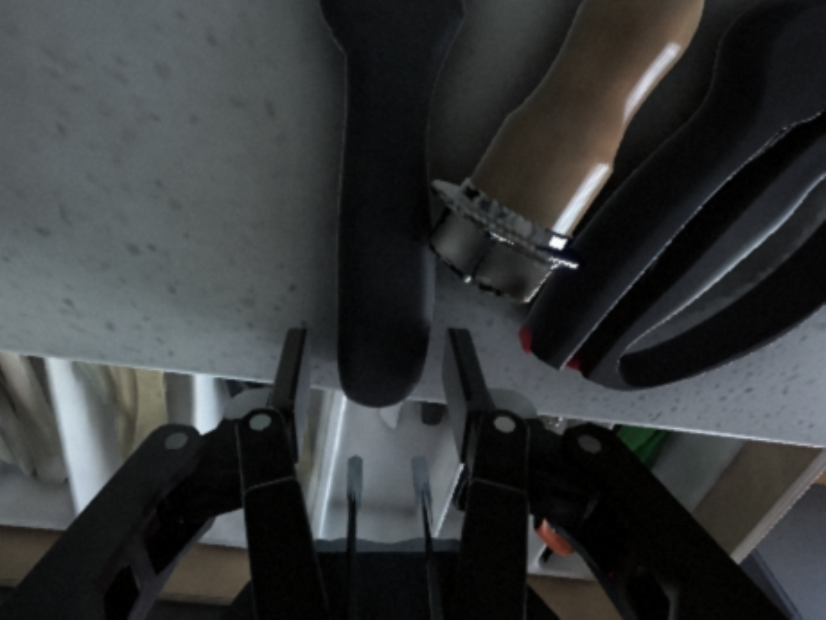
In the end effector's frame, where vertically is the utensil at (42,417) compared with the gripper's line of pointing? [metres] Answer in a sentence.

Offset is 0.169 m down.

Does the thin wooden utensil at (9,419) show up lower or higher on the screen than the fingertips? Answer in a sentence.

In the image, the thin wooden utensil at (9,419) appears lower than the fingertips.

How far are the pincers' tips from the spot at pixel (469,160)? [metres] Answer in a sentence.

The gap is 0.067 m.

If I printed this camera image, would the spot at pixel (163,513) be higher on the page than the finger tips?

Nope.

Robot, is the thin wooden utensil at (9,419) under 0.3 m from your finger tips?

Nope.

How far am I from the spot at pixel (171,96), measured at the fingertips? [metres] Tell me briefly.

Around 0.097 m, I'd say.

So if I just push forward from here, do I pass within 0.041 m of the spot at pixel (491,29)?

Nope.

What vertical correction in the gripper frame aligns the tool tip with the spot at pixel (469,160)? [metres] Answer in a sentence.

Shift 0.061 m up.

